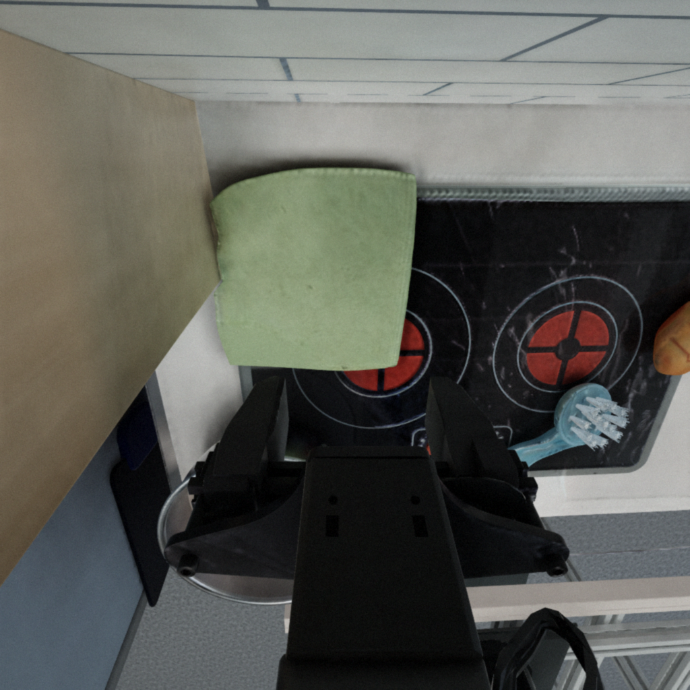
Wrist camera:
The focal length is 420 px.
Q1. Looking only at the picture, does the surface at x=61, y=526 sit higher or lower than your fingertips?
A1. Lower

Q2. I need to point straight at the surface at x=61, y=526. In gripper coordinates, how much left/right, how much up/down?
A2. Left 19.6 cm, down 14.6 cm

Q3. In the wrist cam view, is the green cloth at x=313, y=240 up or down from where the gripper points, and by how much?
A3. Up 4.1 cm

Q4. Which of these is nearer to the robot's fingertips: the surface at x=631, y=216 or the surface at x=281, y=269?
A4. The surface at x=281, y=269

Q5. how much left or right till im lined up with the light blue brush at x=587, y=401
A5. Right 14.2 cm

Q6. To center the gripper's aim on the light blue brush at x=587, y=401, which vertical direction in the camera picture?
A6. Down

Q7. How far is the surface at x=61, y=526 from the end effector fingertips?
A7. Approx. 24.9 cm

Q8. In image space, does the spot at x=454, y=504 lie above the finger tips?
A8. Nope

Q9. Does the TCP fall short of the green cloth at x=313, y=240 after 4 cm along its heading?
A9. Yep

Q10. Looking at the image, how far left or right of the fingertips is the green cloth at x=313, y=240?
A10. Left 2.1 cm

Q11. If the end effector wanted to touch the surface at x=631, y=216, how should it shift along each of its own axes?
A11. Right 14.6 cm, up 4.8 cm, forward 9.5 cm

